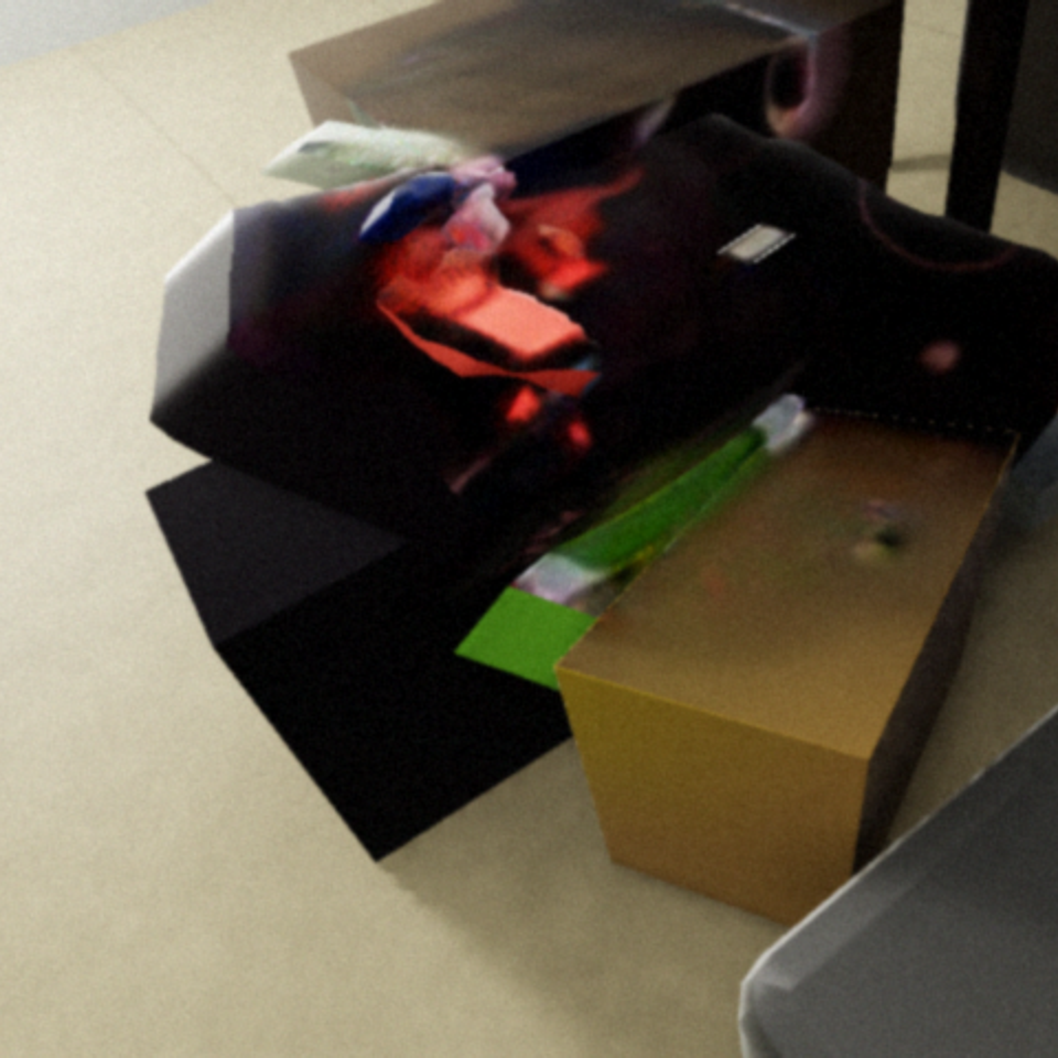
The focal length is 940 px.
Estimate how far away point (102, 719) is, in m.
1.141
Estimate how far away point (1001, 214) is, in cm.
168.4
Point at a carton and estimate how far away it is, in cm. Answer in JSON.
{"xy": [812, 622], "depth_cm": 69.5}
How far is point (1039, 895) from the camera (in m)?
0.626
